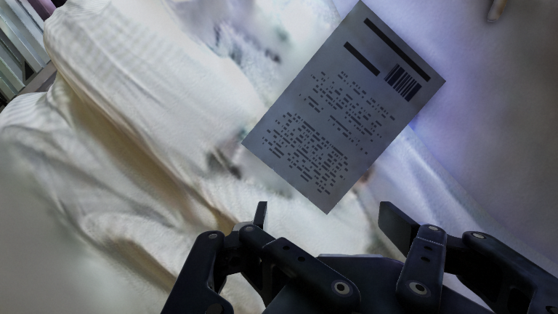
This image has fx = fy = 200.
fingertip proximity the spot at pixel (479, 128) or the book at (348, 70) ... the book at (348, 70)
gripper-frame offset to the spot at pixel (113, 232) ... left 9.4 in, down 2.6 in, forward 2.5 in
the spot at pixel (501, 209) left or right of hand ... right
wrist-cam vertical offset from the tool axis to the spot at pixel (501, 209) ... down 1.6 in
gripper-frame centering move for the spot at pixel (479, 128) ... right 7.9 in, up 2.4 in
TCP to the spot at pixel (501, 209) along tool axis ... 3.2 in
